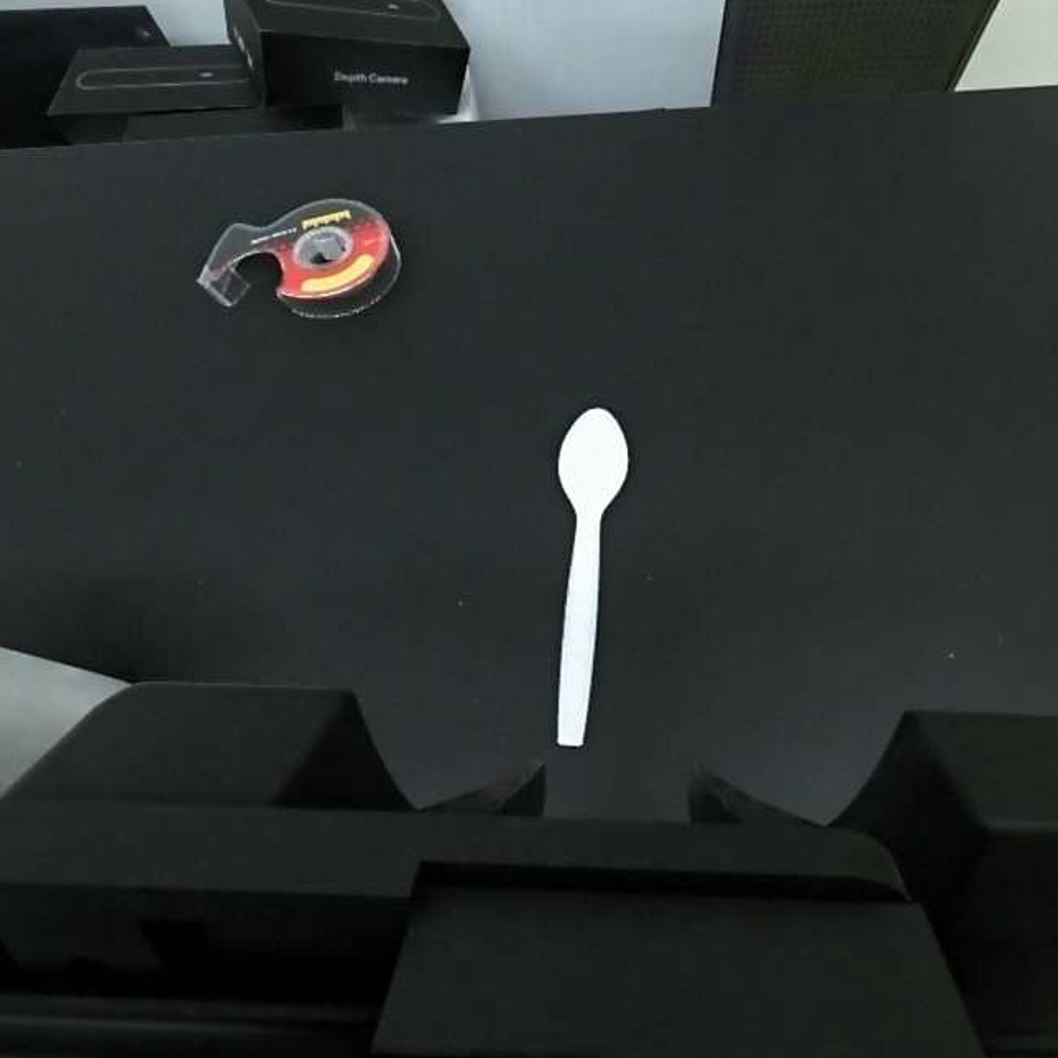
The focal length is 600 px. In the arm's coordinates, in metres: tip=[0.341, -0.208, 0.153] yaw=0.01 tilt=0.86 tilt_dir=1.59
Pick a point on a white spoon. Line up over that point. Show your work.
White spoon: pixel (580, 469)
Where the gripper would land: (616, 771)
Offset right in the picture ~ -0.019 m
Offset up in the picture ~ 0.117 m
Picture right, in the arm's axes = (cos(yaw), sin(yaw)) = (cos(0.01), sin(0.01)) = (1.000, 0.010)
Picture up, in the arm's axes = (-sin(yaw), cos(yaw)) = (-0.010, 1.000)
Move = offset right * picture right + offset up * picture up = -0.019 * (1.000, 0.010) + 0.117 * (-0.010, 1.000) = (-0.020, 0.117) m
Goal = tip + move = (0.341, -0.208) + (-0.020, 0.117) = (0.321, -0.091) m
Length of the move = sqrt((-0.020)**2 + 0.117**2) = 0.119 m
Already lined up (within 0.02 m)? 0.119 >= 0.02, so no
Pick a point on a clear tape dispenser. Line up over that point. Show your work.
Clear tape dispenser: pixel (335, 293)
Where the gripper would land: (616, 771)
Offset right in the picture ~ -0.144 m
Offset up in the picture ~ 0.205 m
Picture right, in the arm's axes = (cos(yaw), sin(yaw)) = (cos(0.01), sin(0.01)) = (1.000, 0.010)
Picture up, in the arm's axes = (-sin(yaw), cos(yaw)) = (-0.010, 1.000)
Move = offset right * picture right + offset up * picture up = -0.144 * (1.000, 0.010) + 0.205 * (-0.010, 1.000) = (-0.146, 0.204) m
Goal = tip + move = (0.341, -0.208) + (-0.146, 0.204) = (0.195, -0.004) m
Length of the move = sqrt((-0.146)**2 + 0.204**2) = 0.251 m
Already lined up (within 0.02 m)? 0.251 >= 0.02, so no
